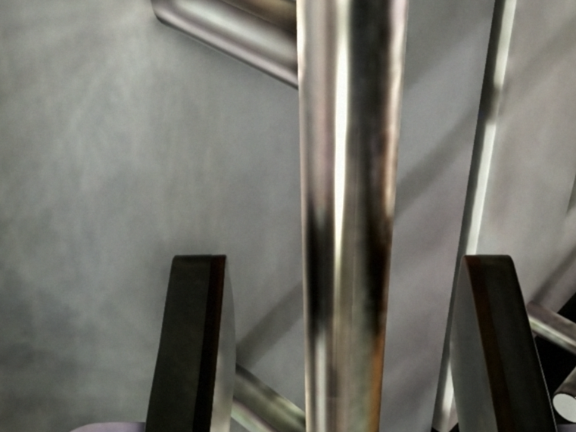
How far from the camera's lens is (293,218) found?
15.0 cm

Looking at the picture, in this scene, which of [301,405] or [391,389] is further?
[391,389]

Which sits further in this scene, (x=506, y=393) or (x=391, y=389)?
(x=391, y=389)

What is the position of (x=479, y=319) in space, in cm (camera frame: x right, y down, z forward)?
(2.3, 1.3, 10.5)

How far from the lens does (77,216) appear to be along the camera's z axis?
11.0 cm

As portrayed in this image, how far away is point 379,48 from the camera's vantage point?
0.08m

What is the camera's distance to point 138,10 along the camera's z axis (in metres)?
0.10

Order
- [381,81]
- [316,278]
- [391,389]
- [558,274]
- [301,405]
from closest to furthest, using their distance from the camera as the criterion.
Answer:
[381,81] → [316,278] → [301,405] → [391,389] → [558,274]

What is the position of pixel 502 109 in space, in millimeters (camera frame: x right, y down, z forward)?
(49, -24, 194)

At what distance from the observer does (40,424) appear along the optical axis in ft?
0.40

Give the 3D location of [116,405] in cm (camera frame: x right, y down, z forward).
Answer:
(-2.7, 2.9, 13.5)

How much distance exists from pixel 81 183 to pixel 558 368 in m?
0.24

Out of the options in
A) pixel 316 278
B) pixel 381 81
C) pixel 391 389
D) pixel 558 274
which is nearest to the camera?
pixel 381 81

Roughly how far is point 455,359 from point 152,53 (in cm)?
5.8

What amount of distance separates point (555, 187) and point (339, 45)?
180 millimetres

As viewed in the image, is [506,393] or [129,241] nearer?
[506,393]

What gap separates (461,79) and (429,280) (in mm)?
56

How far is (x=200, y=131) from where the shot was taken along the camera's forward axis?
0.12 m

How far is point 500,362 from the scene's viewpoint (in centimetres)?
10.0

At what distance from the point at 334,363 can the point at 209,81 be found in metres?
0.04

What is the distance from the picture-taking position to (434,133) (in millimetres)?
177

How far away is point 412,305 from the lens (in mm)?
209
